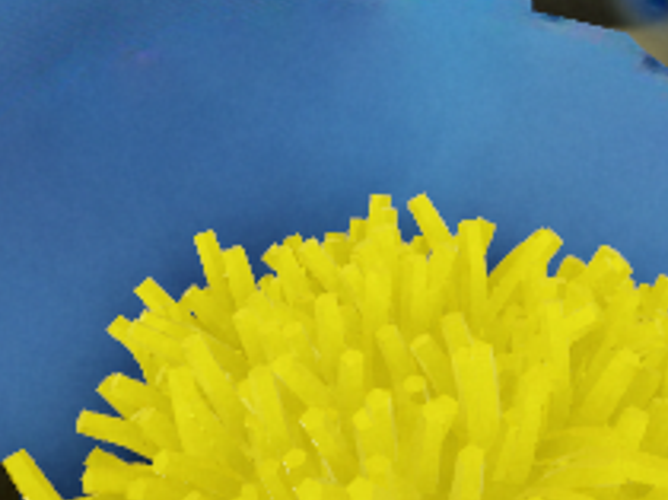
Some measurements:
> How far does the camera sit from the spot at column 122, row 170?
About 6.4 inches
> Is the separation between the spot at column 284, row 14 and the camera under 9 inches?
Yes
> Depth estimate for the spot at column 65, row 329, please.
About 5.8 inches
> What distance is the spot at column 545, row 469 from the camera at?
About 4.2 inches
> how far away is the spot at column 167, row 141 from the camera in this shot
About 6.6 inches
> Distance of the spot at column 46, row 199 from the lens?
About 6.4 inches
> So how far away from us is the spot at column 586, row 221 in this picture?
About 6.0 inches
